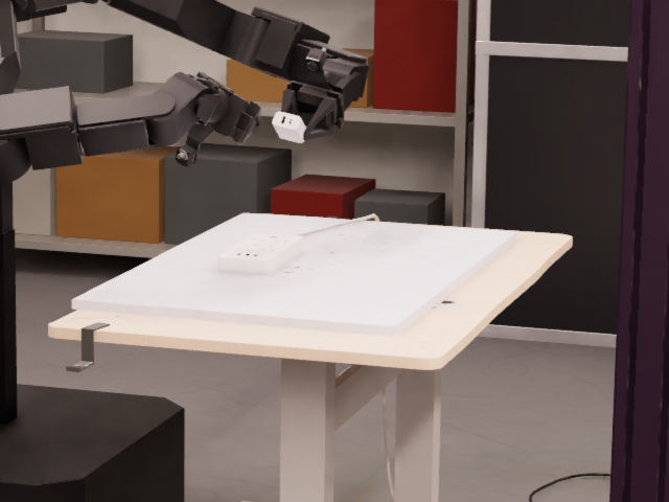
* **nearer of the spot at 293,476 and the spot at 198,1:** the spot at 293,476
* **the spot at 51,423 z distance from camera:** 4.23 metres
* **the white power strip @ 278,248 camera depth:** 3.81 metres
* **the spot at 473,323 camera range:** 3.47 metres
